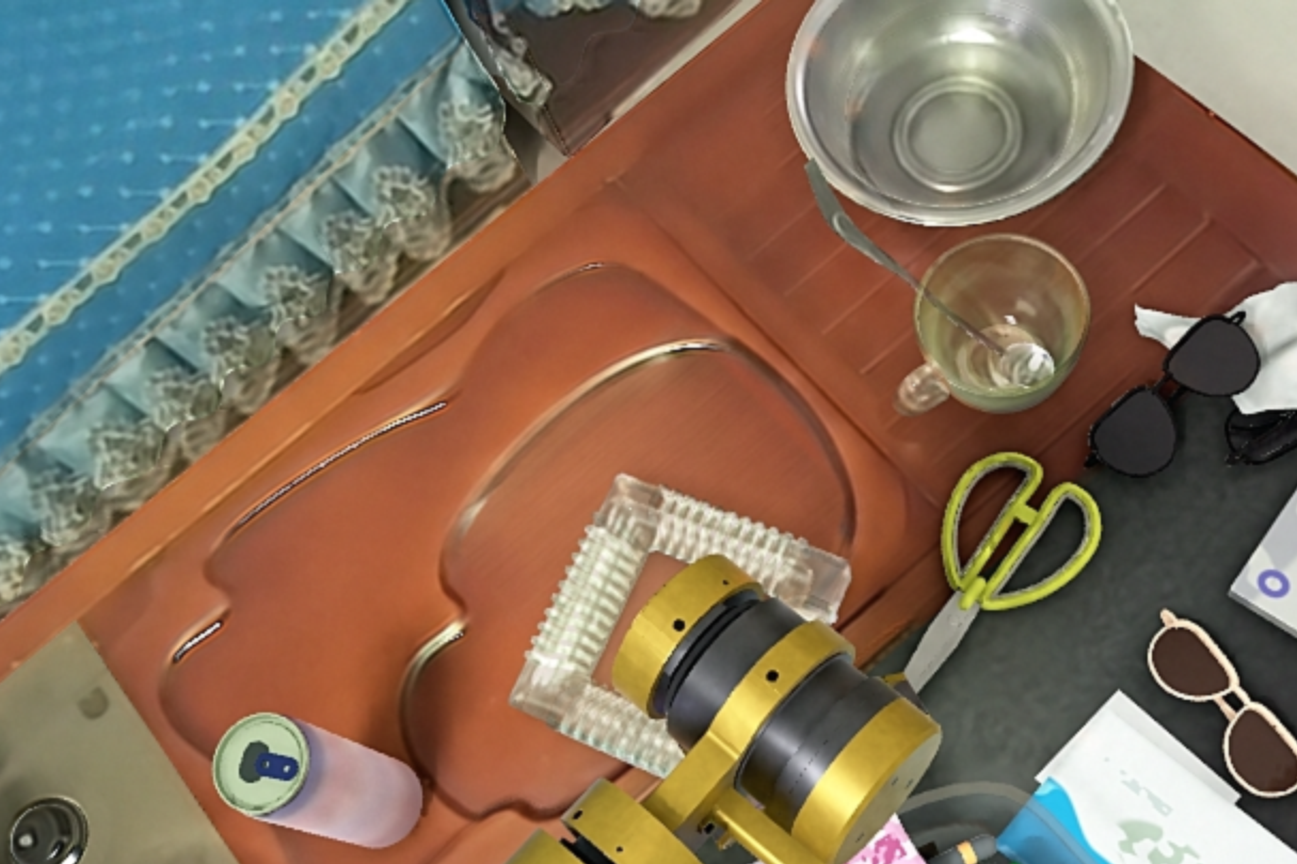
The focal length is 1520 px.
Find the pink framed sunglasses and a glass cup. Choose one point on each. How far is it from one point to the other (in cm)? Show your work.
Pink framed sunglasses: pixel (1174, 647), depth ≈ 92.3 cm
Glass cup: pixel (990, 269), depth ≈ 98.9 cm
Difference across the image ≈ 26.1 cm
Depth difference = 98.9 - 92.3 = 6.6 cm
Distance = sqrt(difference across the image^2 + depth difference^2) = sqrt(26.1^2 + 6.6^2) = 26.9 cm
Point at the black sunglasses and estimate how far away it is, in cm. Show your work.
Position in the image: (1129, 425)
Opposite edges: (1107, 466), (1245, 332)
Apparent size = sqrt((1245 - 1107)^2 + (466 - 332)^2) = 192 px
Real size ≈ 11.9 cm
Depth = focal length * real size / apparent size = 1520 * 11.9 / 192 = 94.2 cm
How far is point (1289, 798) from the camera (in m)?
0.897
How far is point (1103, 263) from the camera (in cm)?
102.2
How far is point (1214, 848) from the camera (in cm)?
89.2
